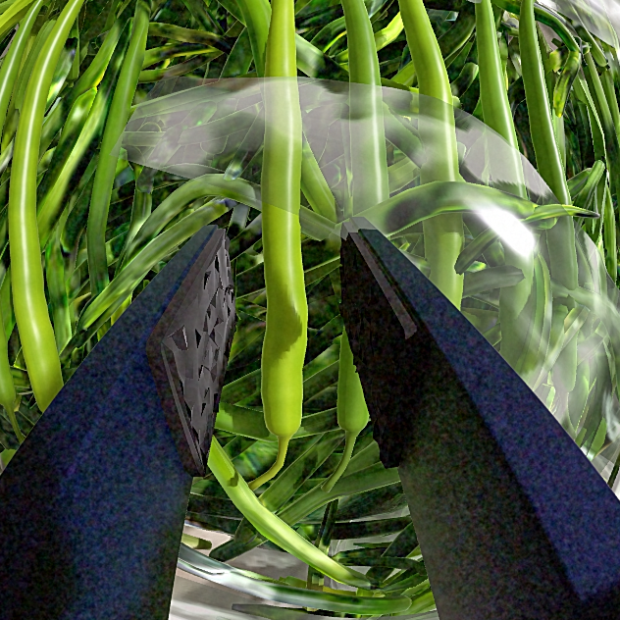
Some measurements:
Input: Roughly how far is the pale green pepper seen at <289, 293> from the thin green pepper seen at <490, 77> in the actual scene?
Output: 4.3 inches
Input: Is the spot at <521, 10> nearer to the camera than the spot at <276, 445>, or the other way round?
Output: the spot at <521, 10>
Input: I want to know how far the spot at <284, 219> is from the spot at <32, 347>.
Output: 4.1 inches
Input: how far away is the spot at <611, 99> from the spot at <173, 189>
Output: 10.4 inches
Input: If I'm looking through this camera, how far away is the thin green pepper seen at <490, 77>?
Output: 4.1 inches
Input: Quick sanity check: the pale green pepper seen at <289, 293> more than 10 inches out from the camera?
Output: no
Input: Depth estimate for the spot at <611, 99>, please.
Output: 5.6 inches
